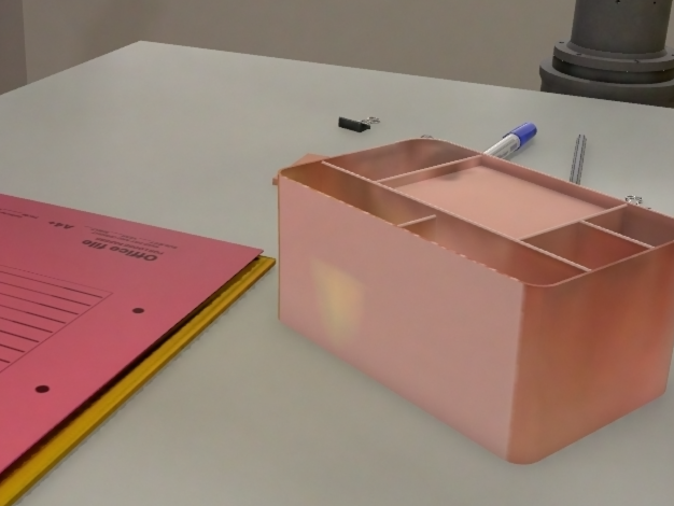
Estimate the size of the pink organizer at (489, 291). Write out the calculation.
Physical size ≈ 22.3 cm
Opposite edges: (278, 233), (670, 366)
Apparent size = √((670 − 278)² + (366 − 233)²) = 414 px
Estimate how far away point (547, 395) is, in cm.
48.9
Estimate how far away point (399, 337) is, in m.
0.546
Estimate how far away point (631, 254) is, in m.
0.525
